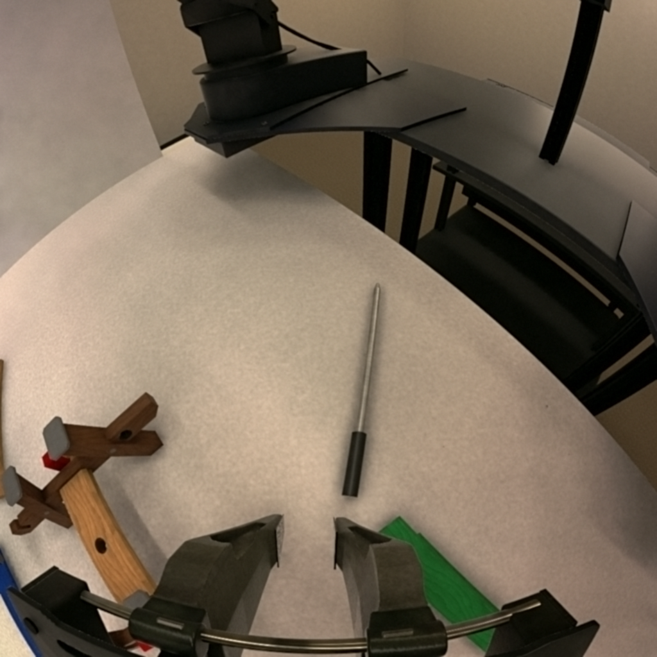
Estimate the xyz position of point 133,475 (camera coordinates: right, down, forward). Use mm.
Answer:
(-160, 120, 210)

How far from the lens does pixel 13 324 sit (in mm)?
307

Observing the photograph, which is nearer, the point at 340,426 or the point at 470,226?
the point at 340,426

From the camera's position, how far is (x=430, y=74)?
424 millimetres

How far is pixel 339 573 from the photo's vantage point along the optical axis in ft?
0.56

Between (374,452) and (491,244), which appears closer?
(374,452)

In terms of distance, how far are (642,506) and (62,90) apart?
2.898 feet

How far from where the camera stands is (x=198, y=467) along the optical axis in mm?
215

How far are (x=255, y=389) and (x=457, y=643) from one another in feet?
0.83

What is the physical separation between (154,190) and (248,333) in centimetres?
33.8

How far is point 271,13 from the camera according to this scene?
208 mm

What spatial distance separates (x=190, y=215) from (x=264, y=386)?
263 mm

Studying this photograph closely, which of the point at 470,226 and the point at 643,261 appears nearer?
the point at 643,261

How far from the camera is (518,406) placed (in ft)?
0.73

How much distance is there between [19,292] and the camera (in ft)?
1.12

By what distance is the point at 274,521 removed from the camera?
5.08 inches

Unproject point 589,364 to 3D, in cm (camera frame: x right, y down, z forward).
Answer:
(60.6, 8.4, 56.9)
